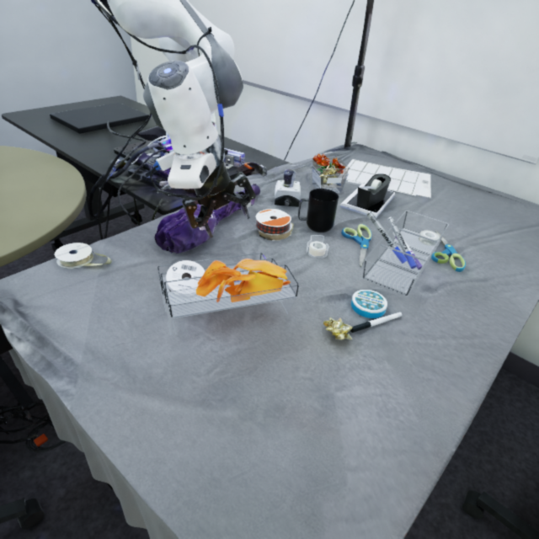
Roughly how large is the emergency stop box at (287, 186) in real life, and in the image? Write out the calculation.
True size ~ 11.2 cm
Opposite edges: (287, 169), (287, 206)
Size in the image = 206 - 169 = 37 px
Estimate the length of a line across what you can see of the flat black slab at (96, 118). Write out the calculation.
True size ~ 34.8 cm
Opposite edges: (61, 124), (140, 111)
Size in the image = sqrt((140 - 61)**2 + (124 - 111)**2) = 80 px
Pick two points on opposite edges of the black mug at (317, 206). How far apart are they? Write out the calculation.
True size ~ 12.5 cm
Opposite edges: (313, 231), (321, 188)
Size in the image = sqrt((321 - 313)**2 + (231 - 188)**2) = 44 px
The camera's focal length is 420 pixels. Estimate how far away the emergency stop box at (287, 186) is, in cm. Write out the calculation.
Depth = focal length * true size / size in the image = 420 * 11.2 / 37 = 127.1 cm
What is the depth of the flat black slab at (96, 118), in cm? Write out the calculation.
Depth = focal length * true size / size in the image = 420 * 34.8 / 80 = 182.7 cm
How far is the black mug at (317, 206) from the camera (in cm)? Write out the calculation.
Depth = focal length * true size / size in the image = 420 * 12.5 / 44 = 119.3 cm
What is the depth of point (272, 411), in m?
0.708
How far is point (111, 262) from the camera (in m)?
1.017
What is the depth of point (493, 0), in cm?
132.9
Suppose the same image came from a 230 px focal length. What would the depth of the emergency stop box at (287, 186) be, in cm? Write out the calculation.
Depth = focal length * true size / size in the image = 230 * 11.2 / 37 = 69.6 cm
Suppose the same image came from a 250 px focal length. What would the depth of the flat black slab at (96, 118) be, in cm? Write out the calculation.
Depth = focal length * true size / size in the image = 250 * 34.8 / 80 = 108.8 cm
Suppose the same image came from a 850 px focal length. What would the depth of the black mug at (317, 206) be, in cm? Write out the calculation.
Depth = focal length * true size / size in the image = 850 * 12.5 / 44 = 241.5 cm
